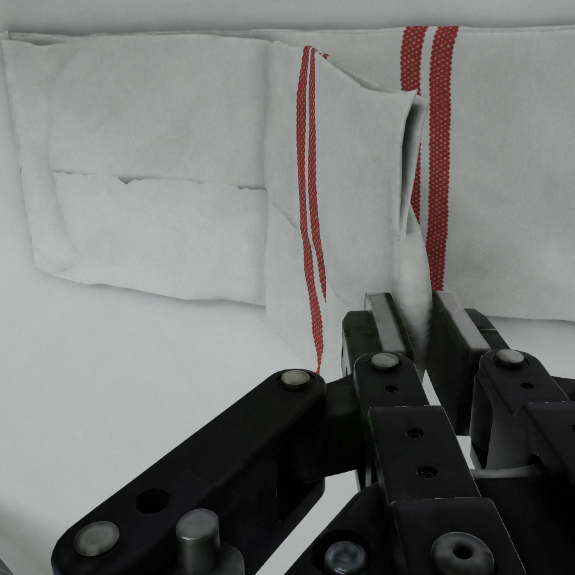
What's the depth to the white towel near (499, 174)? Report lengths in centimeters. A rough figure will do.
about 29cm
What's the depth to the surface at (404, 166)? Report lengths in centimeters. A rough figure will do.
about 16cm
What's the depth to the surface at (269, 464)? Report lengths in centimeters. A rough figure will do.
about 11cm
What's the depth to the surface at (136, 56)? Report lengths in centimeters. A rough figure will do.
about 32cm
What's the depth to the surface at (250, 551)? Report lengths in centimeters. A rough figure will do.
about 10cm
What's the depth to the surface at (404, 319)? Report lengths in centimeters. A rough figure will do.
about 15cm
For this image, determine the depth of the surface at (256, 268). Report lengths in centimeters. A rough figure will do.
about 34cm
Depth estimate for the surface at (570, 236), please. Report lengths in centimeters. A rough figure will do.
about 29cm
